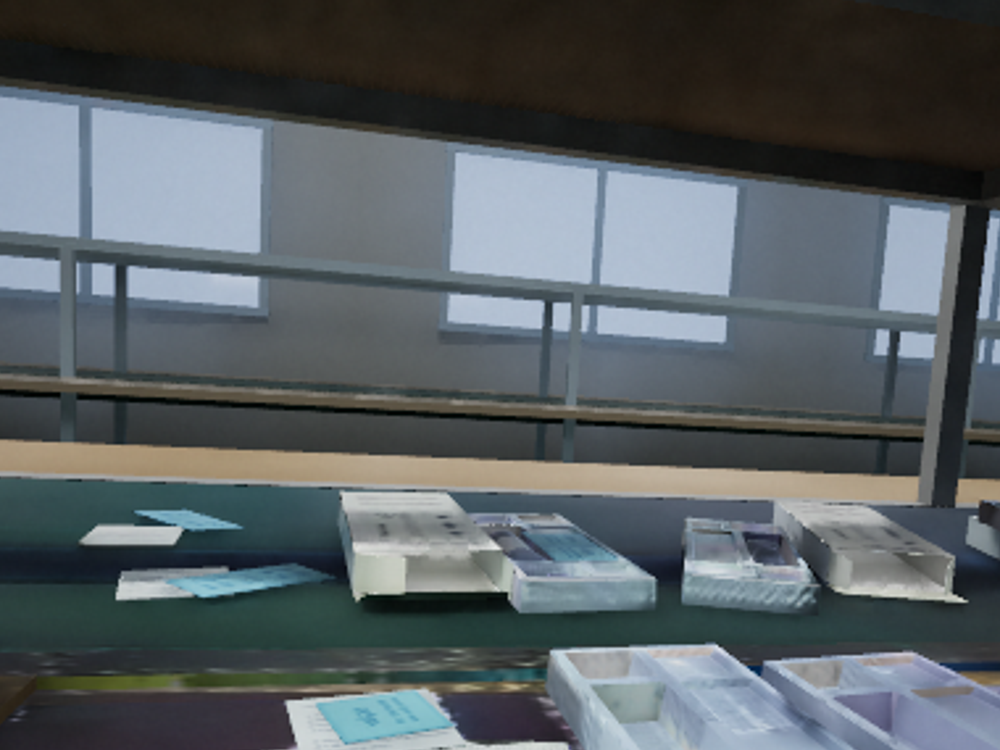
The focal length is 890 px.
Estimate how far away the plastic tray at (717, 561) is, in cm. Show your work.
Physical span ≈ 10.0 cm
Edge pixels: (681, 560), (810, 571)
Span in pixels = √((810 − 681)² + (571 − 560)²) = 129 px
Depth = focal length × physical span / span in pixels = 890 × 10.0 / 129 = 69.0 cm
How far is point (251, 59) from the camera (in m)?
0.925
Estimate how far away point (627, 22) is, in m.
0.756
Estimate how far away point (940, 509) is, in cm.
126.7
